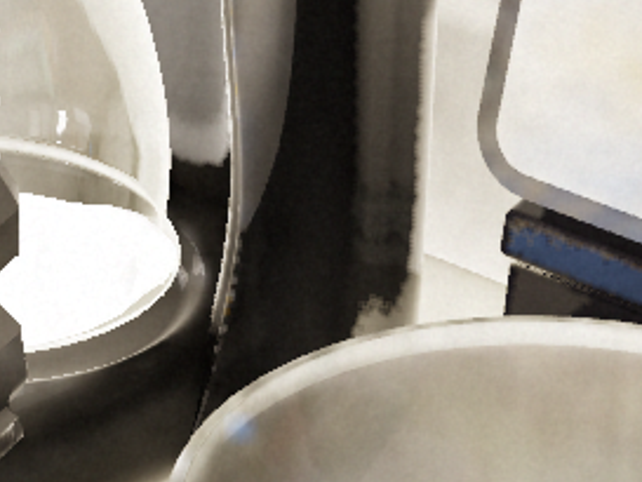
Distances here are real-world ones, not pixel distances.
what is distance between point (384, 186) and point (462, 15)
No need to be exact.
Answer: 13 centimetres
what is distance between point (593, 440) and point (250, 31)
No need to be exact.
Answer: 18 centimetres
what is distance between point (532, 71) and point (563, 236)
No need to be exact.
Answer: 6 centimetres
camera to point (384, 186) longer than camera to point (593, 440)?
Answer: yes
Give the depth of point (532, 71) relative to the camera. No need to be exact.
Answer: 97 centimetres
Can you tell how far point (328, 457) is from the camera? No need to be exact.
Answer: 84 centimetres
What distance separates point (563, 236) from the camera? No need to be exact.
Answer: 100 centimetres
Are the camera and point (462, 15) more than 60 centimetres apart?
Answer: yes
